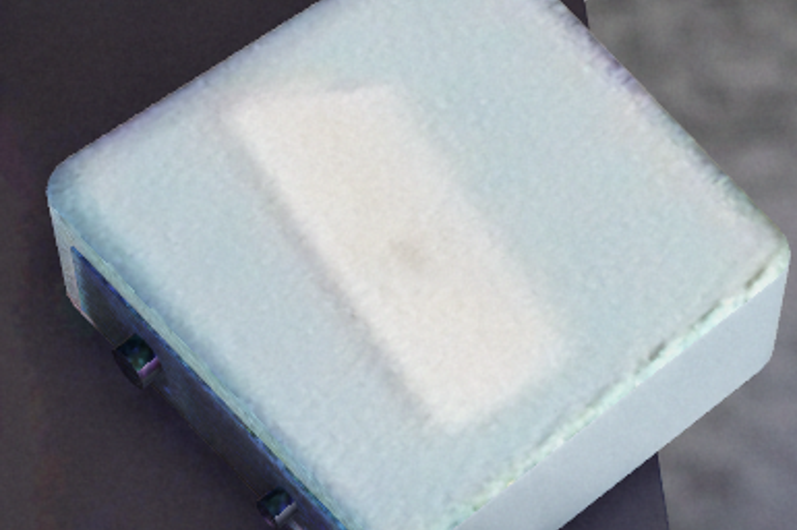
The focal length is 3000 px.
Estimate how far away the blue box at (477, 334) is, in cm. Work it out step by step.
Real size ≈ 12.6 cm
Edges: (248, 44), (602, 492)
Apparent size = √((602 - 248)² + (492 - 44)²) = 571 px
Depth = focal length · real size / apparent size = 3000 · 12.6 / 571 = 66.2 cm
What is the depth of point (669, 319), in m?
0.637
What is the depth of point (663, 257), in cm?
64.5
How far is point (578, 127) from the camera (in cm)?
65.9
